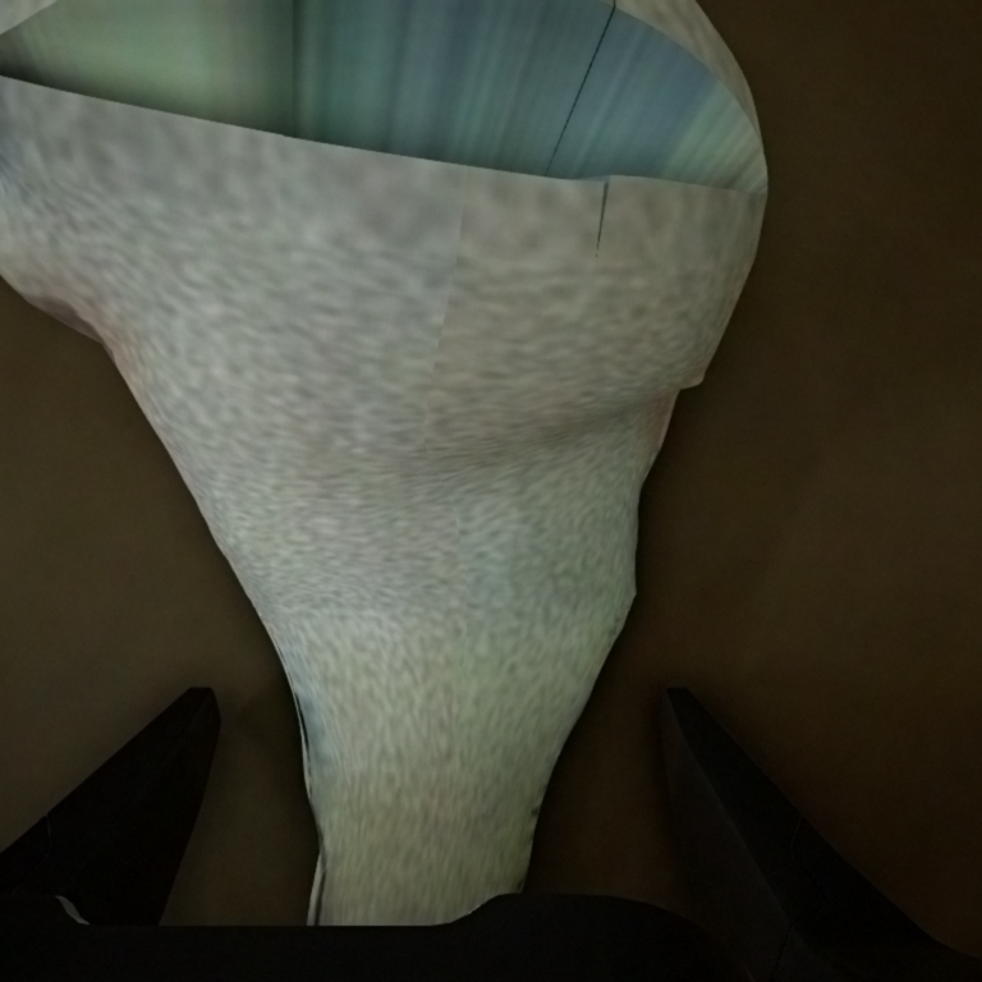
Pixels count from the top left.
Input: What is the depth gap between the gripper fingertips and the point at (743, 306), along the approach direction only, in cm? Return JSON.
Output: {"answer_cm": 5.8}
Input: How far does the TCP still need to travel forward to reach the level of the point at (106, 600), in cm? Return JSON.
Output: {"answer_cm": 1.7}
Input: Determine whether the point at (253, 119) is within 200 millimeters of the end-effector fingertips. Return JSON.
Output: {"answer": true}
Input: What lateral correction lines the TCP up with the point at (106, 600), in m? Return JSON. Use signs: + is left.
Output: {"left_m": 0.069}
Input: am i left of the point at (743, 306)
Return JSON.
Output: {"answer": true}
